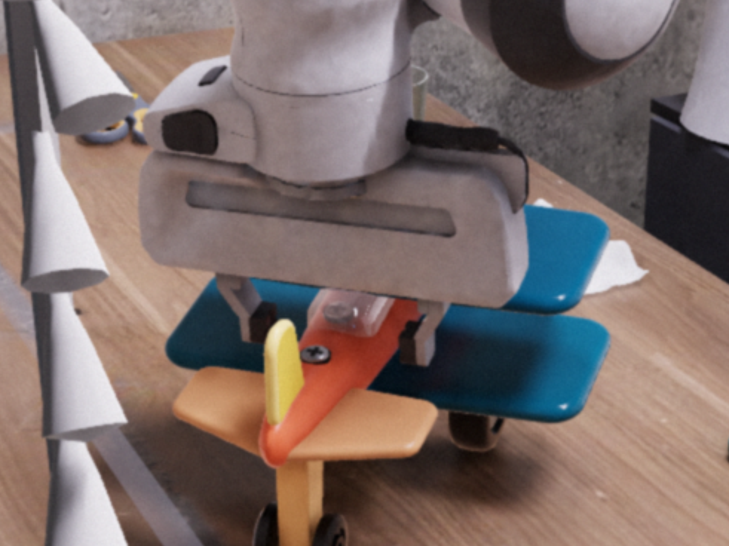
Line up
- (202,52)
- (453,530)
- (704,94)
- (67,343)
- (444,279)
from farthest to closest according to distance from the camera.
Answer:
(202,52)
(704,94)
(453,530)
(444,279)
(67,343)

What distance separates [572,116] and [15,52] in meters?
1.953

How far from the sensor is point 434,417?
102.5 cm

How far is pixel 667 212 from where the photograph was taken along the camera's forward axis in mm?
1780

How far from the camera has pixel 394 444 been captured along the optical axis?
1.004 metres

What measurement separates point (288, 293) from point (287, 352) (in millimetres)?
206

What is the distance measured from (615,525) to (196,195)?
299mm

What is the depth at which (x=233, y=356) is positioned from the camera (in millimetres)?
1149

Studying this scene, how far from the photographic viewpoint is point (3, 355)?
51.90 inches

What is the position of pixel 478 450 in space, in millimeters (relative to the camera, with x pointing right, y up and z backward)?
(67, -104, -1180)

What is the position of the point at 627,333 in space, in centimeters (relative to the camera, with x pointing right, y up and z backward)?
(17.6, -4.0, -135.1)

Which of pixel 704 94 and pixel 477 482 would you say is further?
pixel 704 94

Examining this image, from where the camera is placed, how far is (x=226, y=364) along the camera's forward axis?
114.5cm

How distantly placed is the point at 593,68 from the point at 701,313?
1.641ft

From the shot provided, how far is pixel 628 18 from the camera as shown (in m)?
0.899

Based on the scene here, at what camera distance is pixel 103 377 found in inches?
13.22

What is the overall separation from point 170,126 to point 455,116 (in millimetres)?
806

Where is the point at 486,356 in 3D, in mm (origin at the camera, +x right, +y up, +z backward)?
(68, -47, -1132)

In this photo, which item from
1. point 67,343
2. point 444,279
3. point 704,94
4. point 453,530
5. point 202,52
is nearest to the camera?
point 67,343

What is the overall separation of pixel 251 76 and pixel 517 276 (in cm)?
16.7

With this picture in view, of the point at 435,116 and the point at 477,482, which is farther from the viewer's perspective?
the point at 435,116

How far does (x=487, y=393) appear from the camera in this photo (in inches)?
43.43
